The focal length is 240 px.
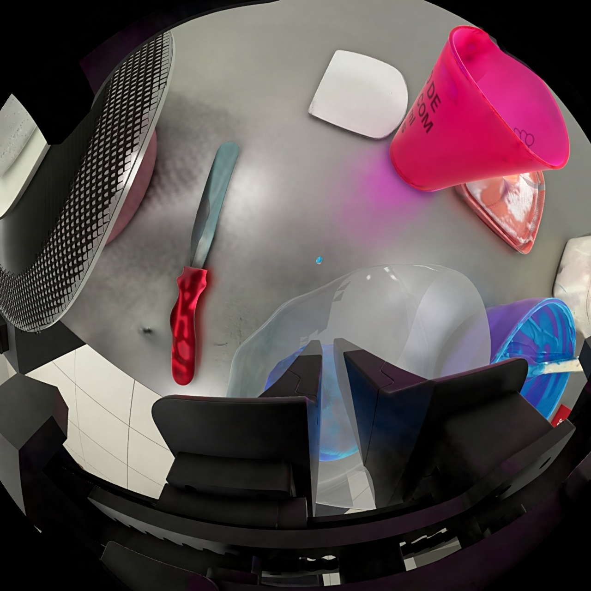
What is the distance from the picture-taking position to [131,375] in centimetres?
20.5

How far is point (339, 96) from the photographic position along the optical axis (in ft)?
0.523

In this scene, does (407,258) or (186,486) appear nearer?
(186,486)

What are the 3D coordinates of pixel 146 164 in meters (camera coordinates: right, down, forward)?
(-0.134, -0.118, 0.164)

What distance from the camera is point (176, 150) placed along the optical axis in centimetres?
17.1

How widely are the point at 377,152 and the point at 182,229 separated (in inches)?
7.05

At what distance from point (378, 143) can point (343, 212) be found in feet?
0.243

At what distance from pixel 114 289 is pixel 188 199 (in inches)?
4.63

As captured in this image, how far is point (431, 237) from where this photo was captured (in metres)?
0.182

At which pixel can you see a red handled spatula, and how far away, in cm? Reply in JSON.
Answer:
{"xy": [216, 179], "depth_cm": 17.4}

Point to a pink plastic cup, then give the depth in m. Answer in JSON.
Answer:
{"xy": [460, 119], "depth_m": 0.073}

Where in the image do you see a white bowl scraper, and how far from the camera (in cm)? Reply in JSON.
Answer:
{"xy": [366, 81], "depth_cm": 15.5}

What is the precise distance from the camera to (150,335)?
19.8cm

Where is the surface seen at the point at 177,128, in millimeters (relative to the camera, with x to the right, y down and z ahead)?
(-110, -156, 168)

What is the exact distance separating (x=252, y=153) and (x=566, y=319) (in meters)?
0.316

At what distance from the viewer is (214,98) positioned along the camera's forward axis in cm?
16.3

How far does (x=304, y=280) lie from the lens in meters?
0.189

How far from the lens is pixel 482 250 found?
18.3cm

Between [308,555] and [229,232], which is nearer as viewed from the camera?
[308,555]

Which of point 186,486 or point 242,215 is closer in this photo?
point 186,486

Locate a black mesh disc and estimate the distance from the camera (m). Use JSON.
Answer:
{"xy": [62, 174], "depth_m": 0.081}
